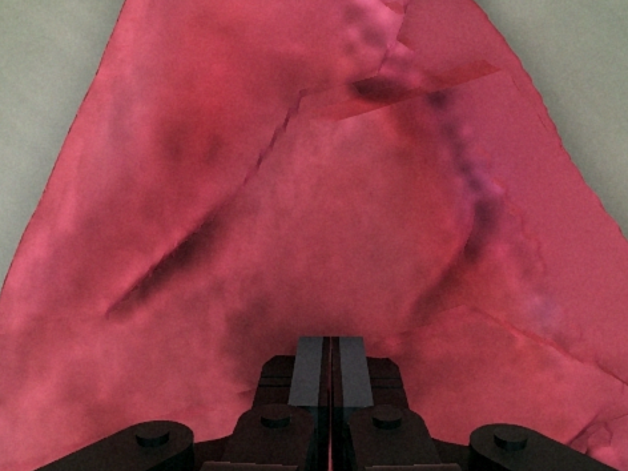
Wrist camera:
measured depth of pixel (592,1):
16.4 centimetres
closer to camera (pixel (467,325) vs pixel (535,469)):
pixel (535,469)
pixel (407,449)-to-pixel (534,355) depth gap:
5.1 centimetres
pixel (487,67) camera distance:
15.5 centimetres
range to pixel (153,385):
16.2 centimetres
distance pixel (467,325) to pixel (535,469):
5.3 centimetres
